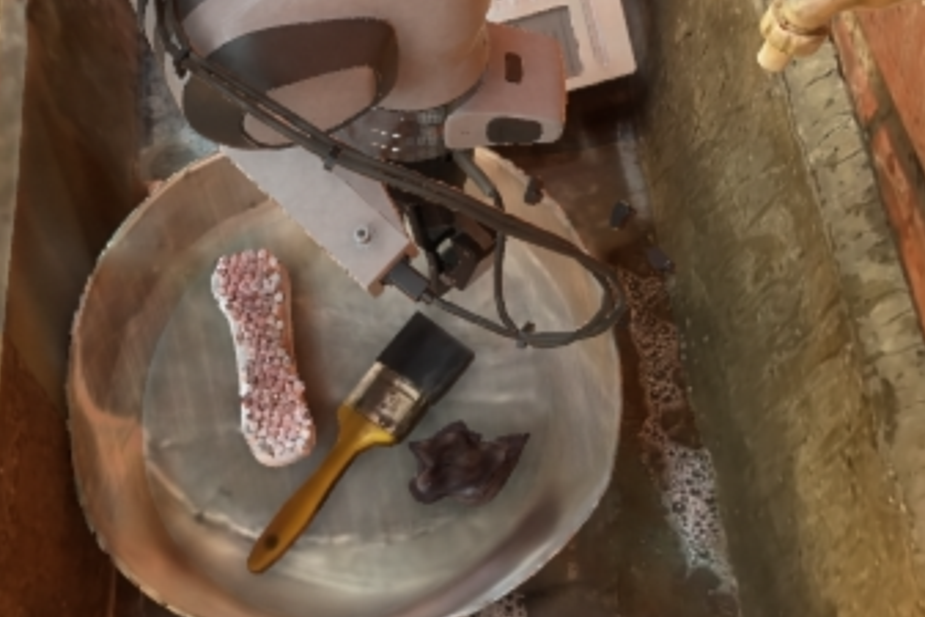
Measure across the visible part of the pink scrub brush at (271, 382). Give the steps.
Physical span ≈ 16.0 cm
Edges: (244, 252), (289, 463)
Apparent span = √((289 - 244)² + (463 - 252)²) = 216 px
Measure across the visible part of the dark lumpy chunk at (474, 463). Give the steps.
Physical span ≈ 7.0 cm
Edges: (414, 460), (515, 466)
Apparent span = √((515 - 414)² + (466 - 460)²) = 101 px
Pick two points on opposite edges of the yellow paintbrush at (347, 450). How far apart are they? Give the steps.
Physical span ≈ 22.3 cm
Edges: (247, 567), (449, 331)
Apparent span = √((449 - 247)² + (567 - 331)²) = 311 px
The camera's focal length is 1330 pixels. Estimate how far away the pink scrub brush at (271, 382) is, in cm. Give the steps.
Distance = focal length × physical span / apparent span = 1330 × 16.0 / 216 = 98.5 cm
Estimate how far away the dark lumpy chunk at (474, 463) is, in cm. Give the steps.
Distance = focal length × physical span / apparent span = 1330 × 7.0 / 101 = 92.2 cm
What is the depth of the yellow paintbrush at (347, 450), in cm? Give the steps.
Distance = focal length × physical span / apparent span = 1330 × 22.3 / 311 = 95.4 cm
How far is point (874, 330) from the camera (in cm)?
79.7
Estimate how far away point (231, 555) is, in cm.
94.4
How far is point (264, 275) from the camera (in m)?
0.99
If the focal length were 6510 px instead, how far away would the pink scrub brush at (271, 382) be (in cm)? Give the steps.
Distance = focal length × physical span / apparent span = 6510 × 16.0 / 216 = 482.2 cm
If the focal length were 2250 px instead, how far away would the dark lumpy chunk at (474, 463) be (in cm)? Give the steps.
Distance = focal length × physical span / apparent span = 2250 × 7.0 / 101 = 155.9 cm
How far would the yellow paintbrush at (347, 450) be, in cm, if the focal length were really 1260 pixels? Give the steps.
Distance = focal length × physical span / apparent span = 1260 × 22.3 / 311 = 90.3 cm
